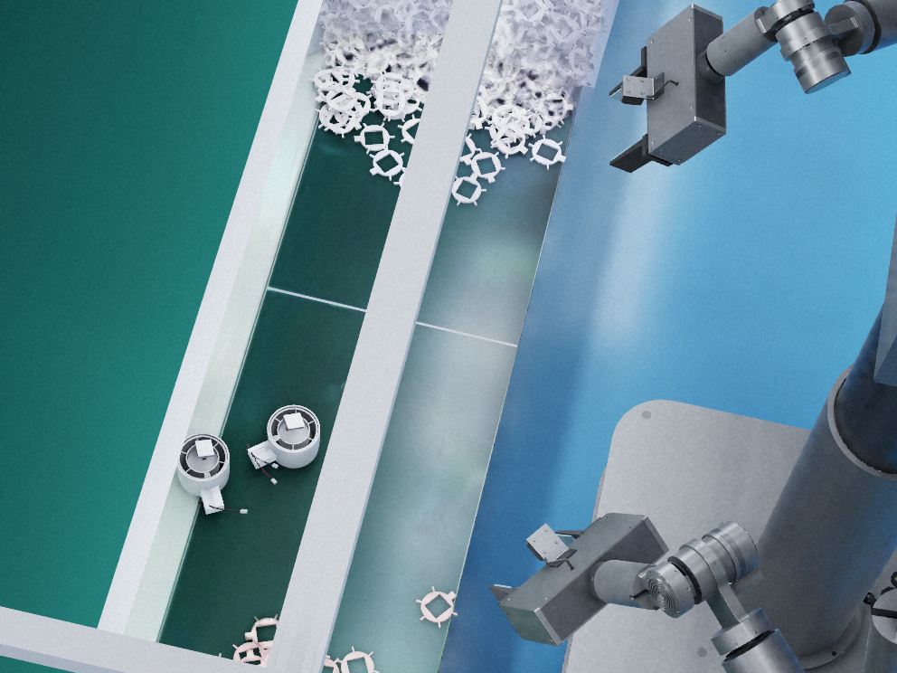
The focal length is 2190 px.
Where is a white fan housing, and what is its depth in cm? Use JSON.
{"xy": [287, 431], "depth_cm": 258.3}
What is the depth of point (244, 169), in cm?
225.1
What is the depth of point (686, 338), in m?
3.61
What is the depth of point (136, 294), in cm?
217.7
